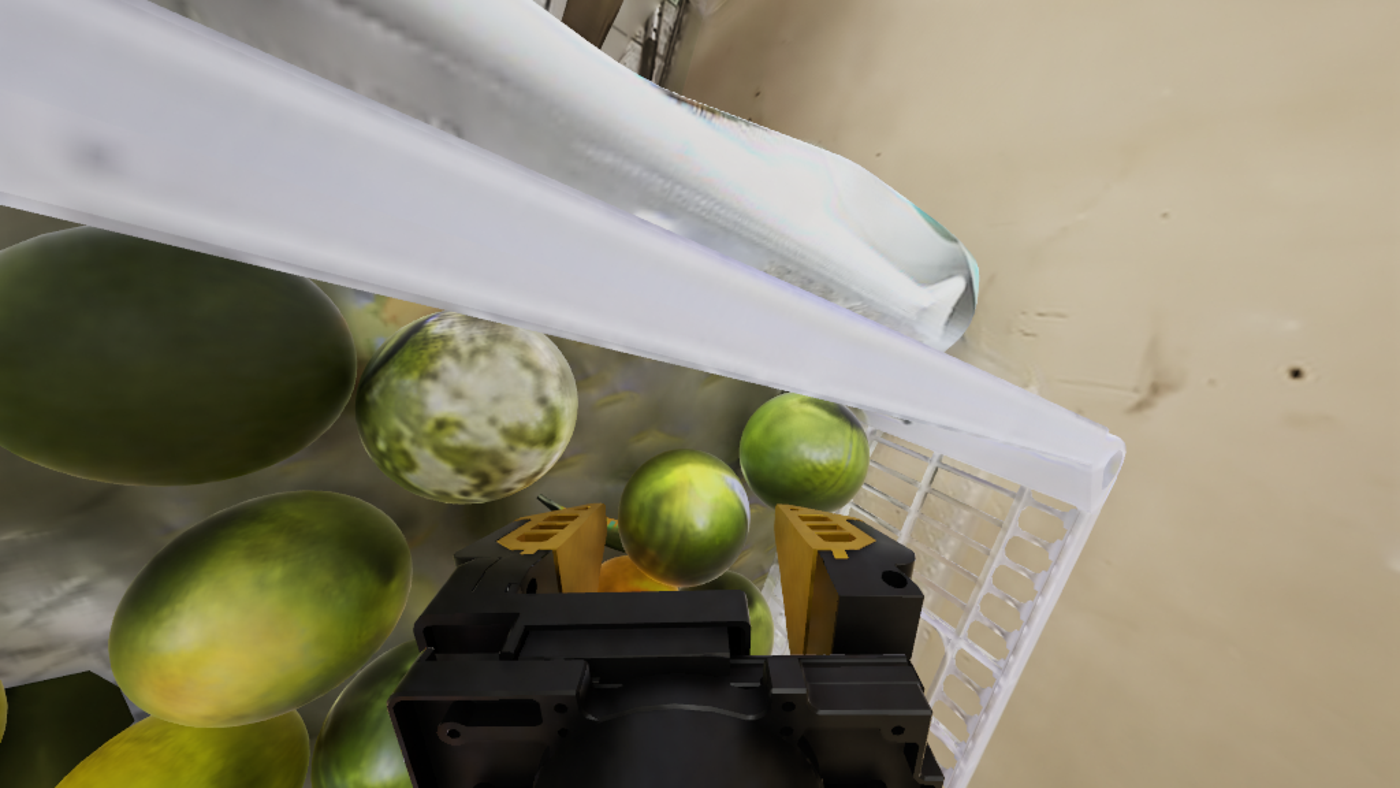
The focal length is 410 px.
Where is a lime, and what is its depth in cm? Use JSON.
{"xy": [700, 506], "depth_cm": 16.0}
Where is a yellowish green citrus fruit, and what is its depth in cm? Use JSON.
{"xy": [245, 580], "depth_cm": 9.7}
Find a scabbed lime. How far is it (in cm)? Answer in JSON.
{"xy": [484, 441], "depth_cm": 10.6}
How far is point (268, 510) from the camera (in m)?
0.11
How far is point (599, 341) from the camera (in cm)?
4.3
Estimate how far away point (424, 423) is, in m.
0.10
